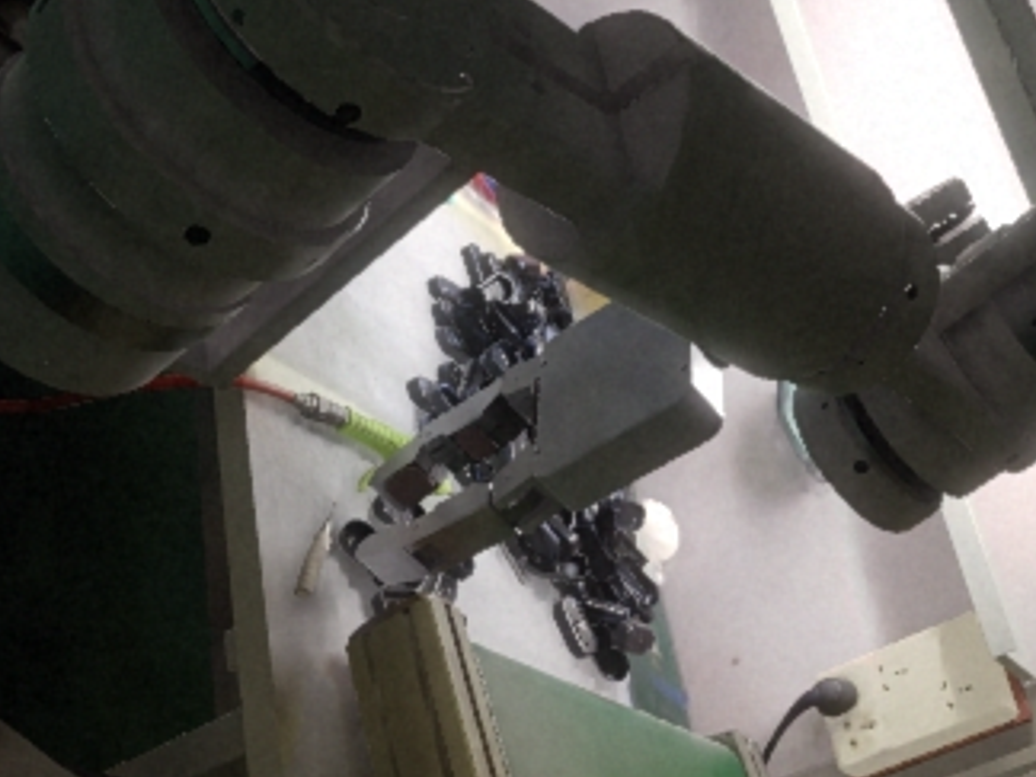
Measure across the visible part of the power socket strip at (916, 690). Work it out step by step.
Real size ~ 10.3 cm
Opposite edges: (898, 642), (941, 754)
Size in pixels = sqrt((941 - 898)**2 + (754 - 642)**2) = 120 px
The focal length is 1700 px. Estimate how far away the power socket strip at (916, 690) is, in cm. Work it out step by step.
Depth = focal length * real size / size in pixels = 1700 * 10.3 / 120 = 145.9 cm
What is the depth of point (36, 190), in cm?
50.9
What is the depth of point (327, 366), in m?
1.334
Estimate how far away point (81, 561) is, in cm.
213.5
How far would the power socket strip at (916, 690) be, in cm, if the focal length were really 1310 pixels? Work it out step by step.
Depth = focal length * real size / size in pixels = 1310 * 10.3 / 120 = 112.4 cm
